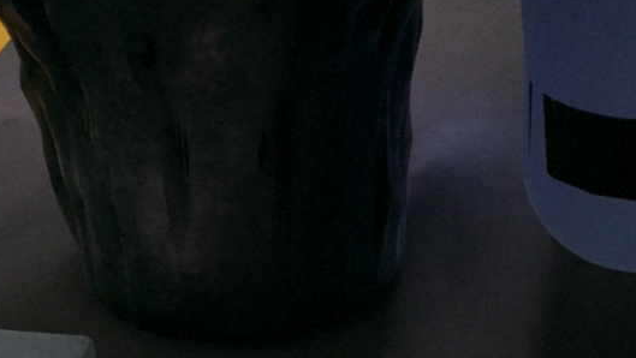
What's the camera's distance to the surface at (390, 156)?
83.3 centimeters

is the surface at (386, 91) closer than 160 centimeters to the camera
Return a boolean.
True

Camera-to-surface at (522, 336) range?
83.3 centimeters

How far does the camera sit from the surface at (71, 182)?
83.5 centimeters

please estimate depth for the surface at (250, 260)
80.9 centimeters

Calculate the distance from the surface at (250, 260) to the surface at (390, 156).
9.2 centimeters

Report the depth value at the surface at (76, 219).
86.6 centimeters

